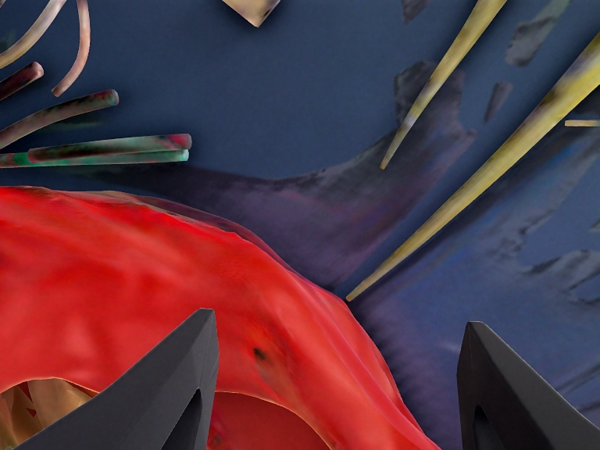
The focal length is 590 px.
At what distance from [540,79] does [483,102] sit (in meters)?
0.02

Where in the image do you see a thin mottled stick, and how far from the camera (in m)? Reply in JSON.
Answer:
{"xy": [123, 144], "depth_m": 0.246}

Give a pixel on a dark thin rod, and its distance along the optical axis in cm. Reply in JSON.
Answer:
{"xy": [19, 79], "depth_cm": 25.6}

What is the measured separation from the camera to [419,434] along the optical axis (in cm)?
19.1

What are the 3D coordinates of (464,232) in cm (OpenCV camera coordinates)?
(6.2, 0.3, 22.0)

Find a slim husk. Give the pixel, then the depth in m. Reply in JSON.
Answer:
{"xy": [558, 108], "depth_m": 0.197}

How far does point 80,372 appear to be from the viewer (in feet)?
0.58

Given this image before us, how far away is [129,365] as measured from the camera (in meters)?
0.18

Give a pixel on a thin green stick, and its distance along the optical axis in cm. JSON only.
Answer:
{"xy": [154, 157], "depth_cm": 24.7}

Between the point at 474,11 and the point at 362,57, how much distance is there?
44mm

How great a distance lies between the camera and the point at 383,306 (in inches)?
9.19

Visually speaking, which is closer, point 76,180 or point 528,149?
point 528,149

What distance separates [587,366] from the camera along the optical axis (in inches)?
8.36

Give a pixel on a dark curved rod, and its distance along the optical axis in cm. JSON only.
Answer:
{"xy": [42, 119], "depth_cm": 25.7}

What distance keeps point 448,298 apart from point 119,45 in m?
0.17

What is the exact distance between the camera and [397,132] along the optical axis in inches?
8.61

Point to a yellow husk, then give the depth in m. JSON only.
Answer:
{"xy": [481, 12], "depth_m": 0.199}

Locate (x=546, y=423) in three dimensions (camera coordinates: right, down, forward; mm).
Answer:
(31, 25, 73)

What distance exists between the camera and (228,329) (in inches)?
6.90

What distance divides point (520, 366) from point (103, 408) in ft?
0.20

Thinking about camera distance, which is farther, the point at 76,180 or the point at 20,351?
the point at 76,180

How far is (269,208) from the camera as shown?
0.799ft

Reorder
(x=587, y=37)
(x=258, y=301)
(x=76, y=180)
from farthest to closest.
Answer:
(x=76, y=180) > (x=587, y=37) > (x=258, y=301)
